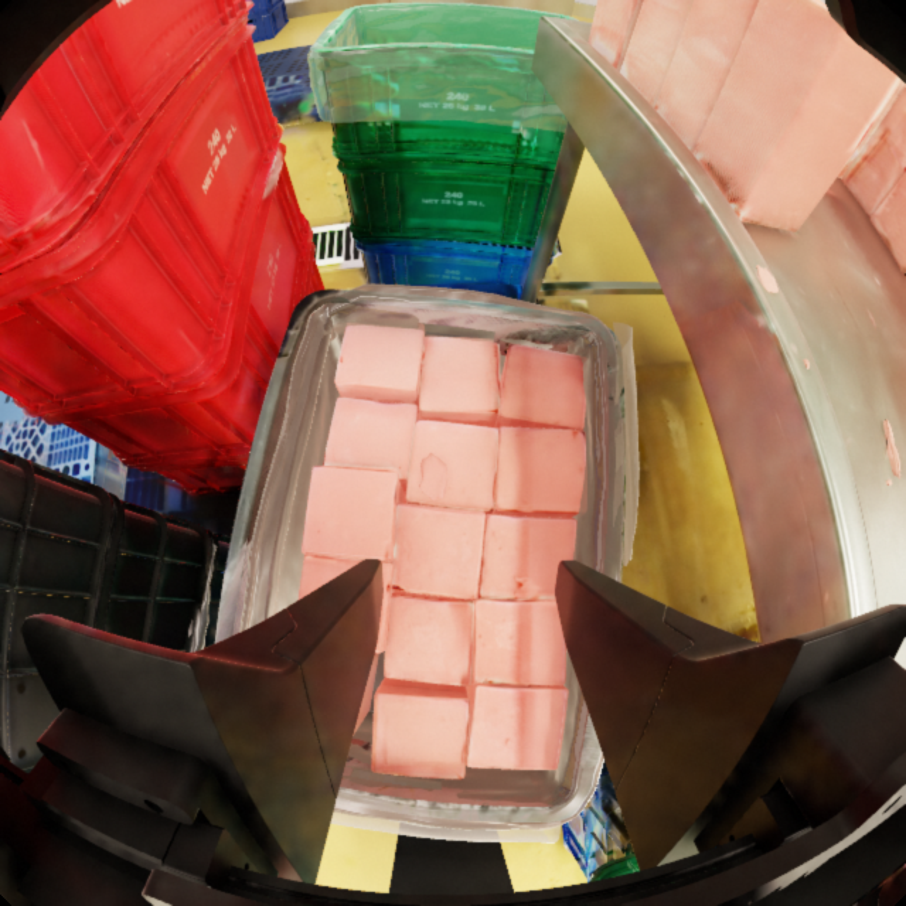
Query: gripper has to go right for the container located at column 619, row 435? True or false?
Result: true
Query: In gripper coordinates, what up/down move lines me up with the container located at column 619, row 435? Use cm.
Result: Move 2.4 cm down.
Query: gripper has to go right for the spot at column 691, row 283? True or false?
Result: true
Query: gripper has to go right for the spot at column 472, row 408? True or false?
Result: true
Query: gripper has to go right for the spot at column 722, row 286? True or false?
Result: true
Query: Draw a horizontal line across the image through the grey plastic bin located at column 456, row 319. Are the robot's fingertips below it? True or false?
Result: True.
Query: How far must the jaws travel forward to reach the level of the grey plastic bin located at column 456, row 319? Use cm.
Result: Around 37.7 cm to go.
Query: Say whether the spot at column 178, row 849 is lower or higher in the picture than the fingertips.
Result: In the picture, the spot at column 178, row 849 appears lower than the fingertips.
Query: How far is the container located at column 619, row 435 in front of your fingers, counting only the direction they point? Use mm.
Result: 293 mm or so.
